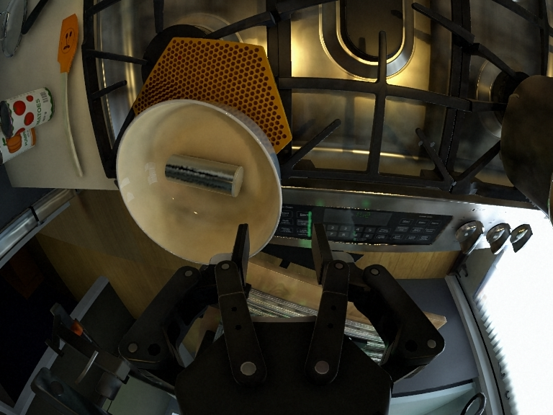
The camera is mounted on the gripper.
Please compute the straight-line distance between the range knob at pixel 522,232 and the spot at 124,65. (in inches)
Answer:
28.1
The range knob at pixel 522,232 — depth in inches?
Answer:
9.9
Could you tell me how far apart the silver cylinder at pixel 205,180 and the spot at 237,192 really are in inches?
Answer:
1.5
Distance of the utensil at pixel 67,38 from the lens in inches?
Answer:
8.6
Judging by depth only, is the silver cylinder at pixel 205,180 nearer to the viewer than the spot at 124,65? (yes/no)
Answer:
Yes.
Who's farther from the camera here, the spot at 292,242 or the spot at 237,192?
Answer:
spot at 292,242
